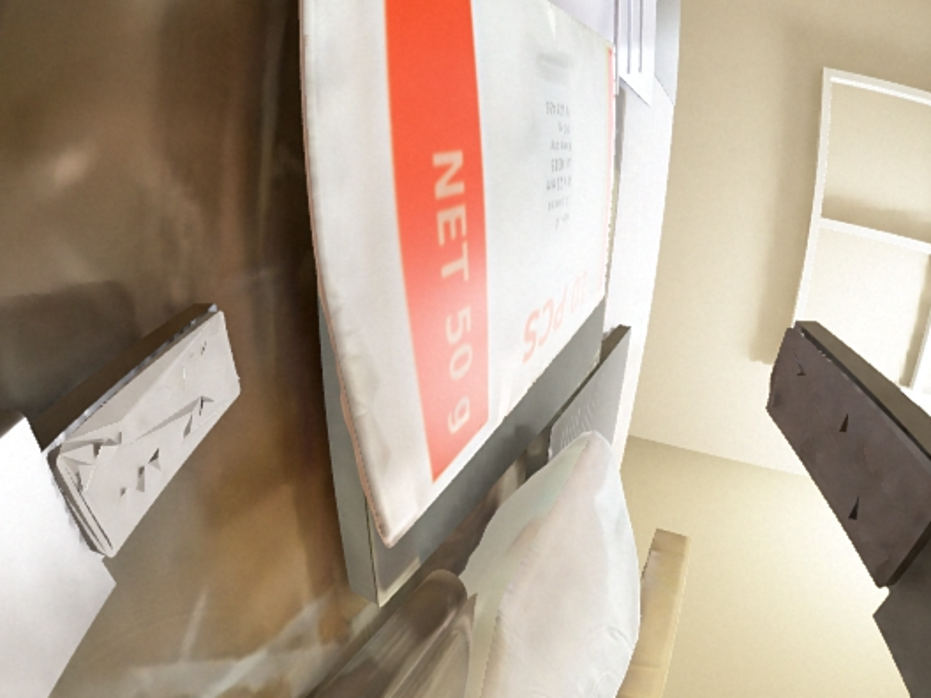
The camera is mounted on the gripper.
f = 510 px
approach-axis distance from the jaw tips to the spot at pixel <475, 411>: 2 inches.
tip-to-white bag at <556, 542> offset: Right by 1 inch, down by 4 inches and forward by 3 inches.
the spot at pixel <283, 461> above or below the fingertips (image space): Below.
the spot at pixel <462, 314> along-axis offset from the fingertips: 2 inches.
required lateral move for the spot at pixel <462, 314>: Left.
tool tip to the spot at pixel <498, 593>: 5 inches.
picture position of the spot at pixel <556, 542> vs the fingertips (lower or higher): Lower.
